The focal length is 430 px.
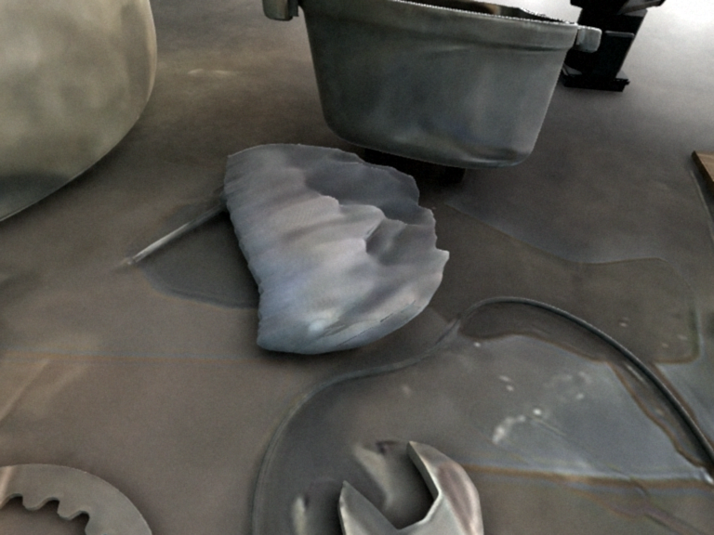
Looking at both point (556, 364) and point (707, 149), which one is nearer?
point (556, 364)

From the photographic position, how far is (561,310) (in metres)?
0.220

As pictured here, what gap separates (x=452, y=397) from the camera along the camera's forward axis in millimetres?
186

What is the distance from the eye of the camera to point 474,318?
0.716ft

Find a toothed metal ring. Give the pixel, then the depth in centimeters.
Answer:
(69, 492), 14.4 centimeters

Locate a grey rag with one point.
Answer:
(323, 205)

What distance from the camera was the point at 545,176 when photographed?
31.7 cm

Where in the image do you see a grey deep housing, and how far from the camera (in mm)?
[438,88], 225 mm

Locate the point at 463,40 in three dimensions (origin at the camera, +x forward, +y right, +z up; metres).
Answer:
(0.211, 0.052, 0.112)

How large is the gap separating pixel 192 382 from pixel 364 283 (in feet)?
0.280

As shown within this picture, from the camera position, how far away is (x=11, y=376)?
180 millimetres

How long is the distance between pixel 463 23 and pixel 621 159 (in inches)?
8.32

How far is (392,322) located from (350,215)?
0.059m

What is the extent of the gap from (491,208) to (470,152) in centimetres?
5.6

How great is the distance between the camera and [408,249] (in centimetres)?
20.2

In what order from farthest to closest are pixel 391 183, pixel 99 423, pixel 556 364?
pixel 391 183 > pixel 556 364 > pixel 99 423

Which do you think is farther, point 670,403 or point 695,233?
point 695,233

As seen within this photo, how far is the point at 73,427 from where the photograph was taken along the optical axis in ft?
0.544

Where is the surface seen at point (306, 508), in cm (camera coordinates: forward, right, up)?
(15.1, -1.8, -8.5)

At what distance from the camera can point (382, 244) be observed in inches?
7.96
